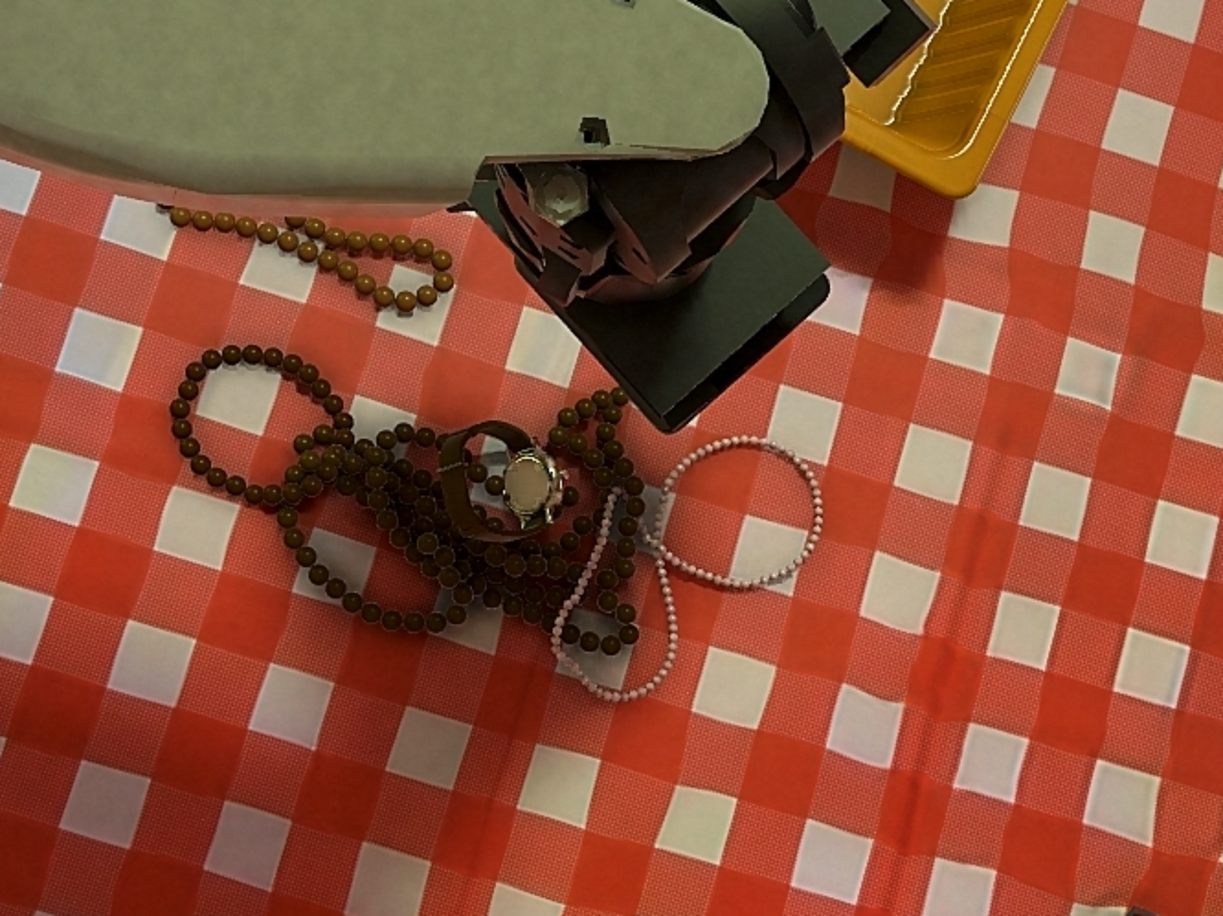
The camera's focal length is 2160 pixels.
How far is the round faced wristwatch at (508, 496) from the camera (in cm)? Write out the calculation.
Physical span ≈ 4.4 cm
Opposite edges: (484, 422), (522, 537)
Apparent span = √((522 − 484)² + (537 − 422)²) = 121 px
Distance = focal length × physical span ÷ apparent span = 2160 × 4.4 ÷ 121 = 78.5 cm
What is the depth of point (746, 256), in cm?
61.0
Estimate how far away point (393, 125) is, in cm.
43.6
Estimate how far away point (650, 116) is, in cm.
44.5
